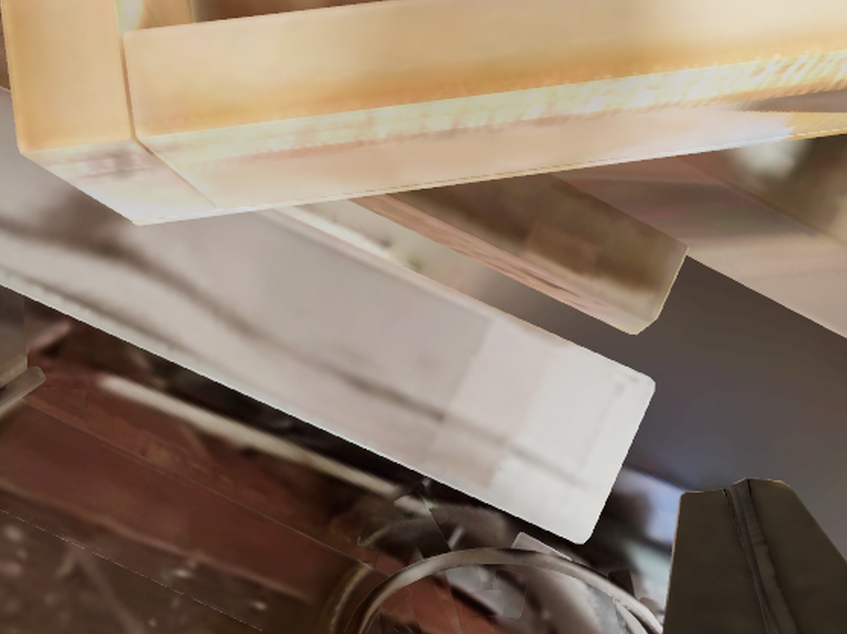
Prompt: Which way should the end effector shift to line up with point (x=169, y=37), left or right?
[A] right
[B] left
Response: [B]

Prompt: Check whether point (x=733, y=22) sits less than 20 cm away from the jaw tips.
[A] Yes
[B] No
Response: [A]

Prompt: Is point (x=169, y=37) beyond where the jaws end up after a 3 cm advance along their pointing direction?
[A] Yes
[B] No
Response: [A]

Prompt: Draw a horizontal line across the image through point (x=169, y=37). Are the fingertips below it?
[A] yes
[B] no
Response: [A]

